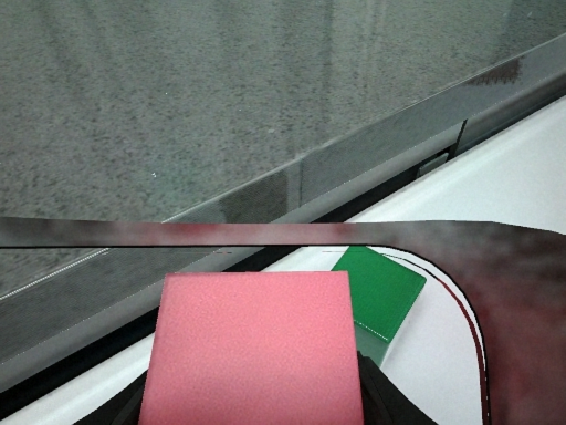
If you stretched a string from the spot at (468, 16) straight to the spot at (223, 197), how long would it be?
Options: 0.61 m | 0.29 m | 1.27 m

0.29 m

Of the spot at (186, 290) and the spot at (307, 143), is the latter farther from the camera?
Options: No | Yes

Yes

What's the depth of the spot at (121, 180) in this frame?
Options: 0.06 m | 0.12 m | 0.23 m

0.23 m

